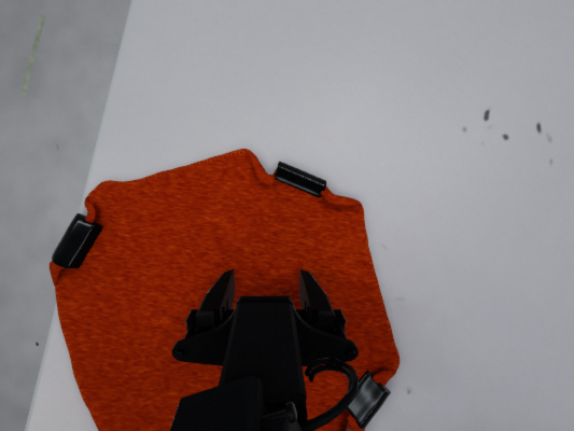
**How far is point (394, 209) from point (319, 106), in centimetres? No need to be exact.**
12 cm

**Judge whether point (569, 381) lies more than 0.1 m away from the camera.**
Yes

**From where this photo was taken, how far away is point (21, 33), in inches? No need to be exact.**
33 in

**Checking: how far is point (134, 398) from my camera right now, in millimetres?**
183 mm

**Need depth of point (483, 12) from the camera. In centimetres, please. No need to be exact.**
22 cm

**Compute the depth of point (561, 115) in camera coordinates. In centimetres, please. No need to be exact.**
23 cm

